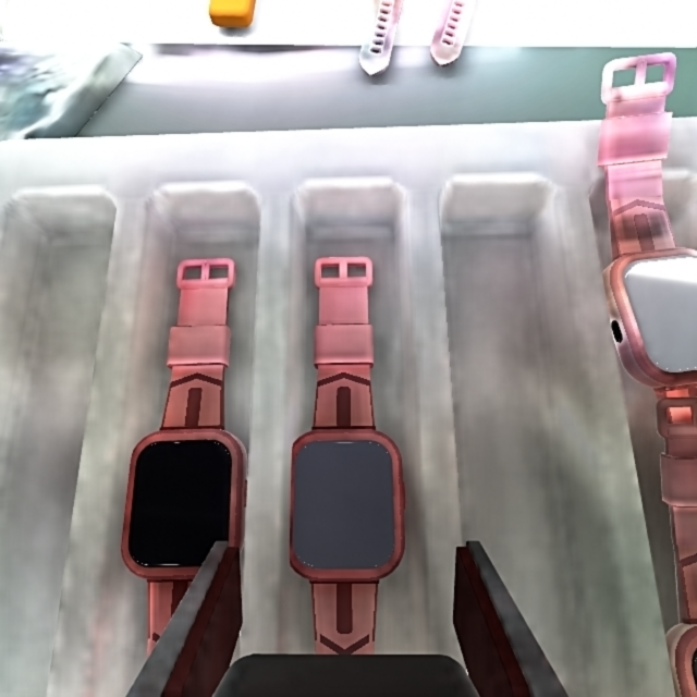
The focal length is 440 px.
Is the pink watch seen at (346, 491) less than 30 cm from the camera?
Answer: yes
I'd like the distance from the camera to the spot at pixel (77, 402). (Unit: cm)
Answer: Approximately 18.7 cm.
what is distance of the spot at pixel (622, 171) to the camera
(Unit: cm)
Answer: I'd estimate 17.8 cm.
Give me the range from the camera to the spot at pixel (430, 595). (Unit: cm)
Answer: It's about 14.4 cm away.
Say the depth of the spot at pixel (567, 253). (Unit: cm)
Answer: Close to 17.5 cm.
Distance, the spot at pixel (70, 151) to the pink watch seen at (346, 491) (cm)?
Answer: Best guess: 18.7 cm.
